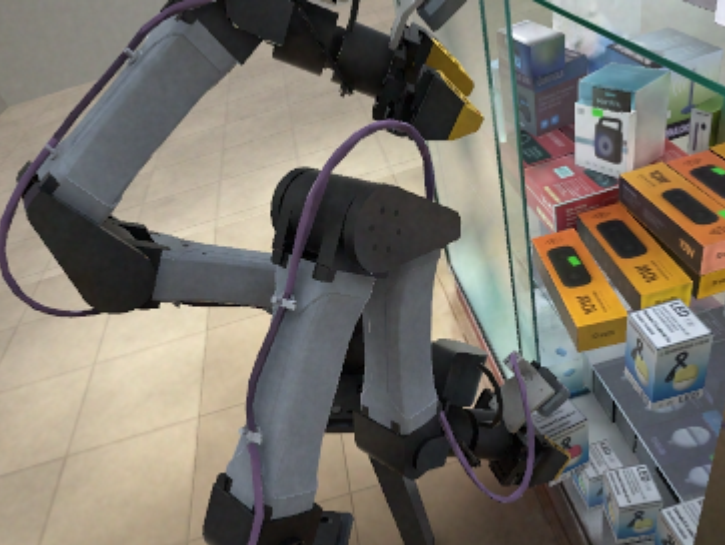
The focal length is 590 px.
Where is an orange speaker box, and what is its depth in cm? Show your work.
Pixel: (653, 195)
Edge pixels: (663, 240), (704, 193)
Apparent size = √((704 - 663)² + (240 - 193)²) = 62 px
Actual size ≈ 7.8 cm
Depth = focal length · actual size / apparent size = 590 · 7.8 / 62 = 74.2 cm
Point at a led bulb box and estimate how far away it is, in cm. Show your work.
Pixel: (633, 515)
Edge pixels: (626, 467), (639, 540)
Apparent size = √((639 - 626)² + (540 - 467)²) = 74 px
Actual size ≈ 10.7 cm
Depth = focal length · actual size / apparent size = 590 · 10.7 / 74 = 85.3 cm
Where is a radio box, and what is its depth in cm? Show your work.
Pixel: (603, 117)
Edge pixels: (605, 88), (605, 174)
Apparent size = 174 - 88 = 86 px
Actual size ≈ 12.8 cm
Depth = focal length · actual size / apparent size = 590 · 12.8 / 86 = 87.8 cm
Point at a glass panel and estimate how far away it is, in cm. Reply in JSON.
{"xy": [521, 257], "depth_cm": 82.5}
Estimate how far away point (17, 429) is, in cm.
161.6
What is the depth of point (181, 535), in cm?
123.3
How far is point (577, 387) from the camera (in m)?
1.156
